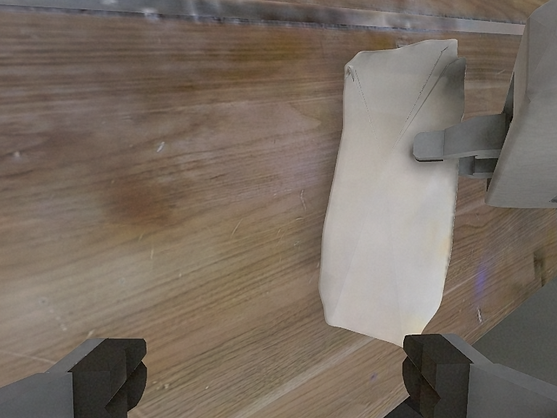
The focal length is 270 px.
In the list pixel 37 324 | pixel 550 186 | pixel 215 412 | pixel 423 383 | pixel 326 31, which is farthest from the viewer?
pixel 326 31

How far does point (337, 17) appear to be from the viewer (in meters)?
0.283

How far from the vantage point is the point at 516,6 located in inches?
17.13

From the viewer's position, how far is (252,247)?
25.4 cm

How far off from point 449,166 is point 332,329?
0.209 meters

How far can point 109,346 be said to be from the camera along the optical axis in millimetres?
75

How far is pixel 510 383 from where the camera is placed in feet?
0.190

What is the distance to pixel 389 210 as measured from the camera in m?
0.190

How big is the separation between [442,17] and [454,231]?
0.291 metres

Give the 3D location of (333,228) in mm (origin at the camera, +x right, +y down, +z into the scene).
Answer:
(44, 15, 210)

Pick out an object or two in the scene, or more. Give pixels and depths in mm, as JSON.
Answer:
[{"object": "white pouch", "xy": [421, 83], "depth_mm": 194}]

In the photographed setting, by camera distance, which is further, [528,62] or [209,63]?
[209,63]

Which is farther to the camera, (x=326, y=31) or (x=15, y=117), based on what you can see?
(x=326, y=31)

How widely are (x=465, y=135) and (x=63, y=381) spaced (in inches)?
7.93

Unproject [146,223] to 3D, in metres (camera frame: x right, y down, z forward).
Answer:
(-0.100, 0.011, 0.216)

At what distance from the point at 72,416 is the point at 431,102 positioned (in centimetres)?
23.2

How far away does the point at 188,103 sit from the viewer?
0.225 meters

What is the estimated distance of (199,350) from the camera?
0.237 meters
